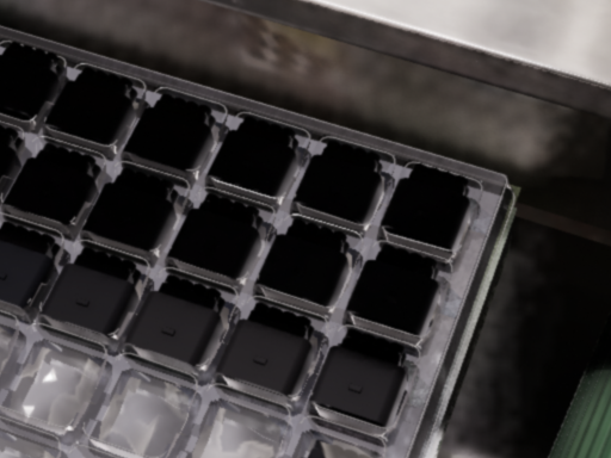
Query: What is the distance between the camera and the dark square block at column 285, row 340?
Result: The camera is 90.1 cm from the dark square block at column 285, row 340.
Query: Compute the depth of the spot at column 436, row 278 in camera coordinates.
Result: 94.4 cm or so.
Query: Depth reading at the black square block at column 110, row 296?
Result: That's 92.0 cm.
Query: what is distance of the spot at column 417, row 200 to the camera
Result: Its depth is about 95.3 cm.
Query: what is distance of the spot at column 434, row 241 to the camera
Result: That's 93.8 cm.
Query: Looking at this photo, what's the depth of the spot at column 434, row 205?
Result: Around 95.0 cm.
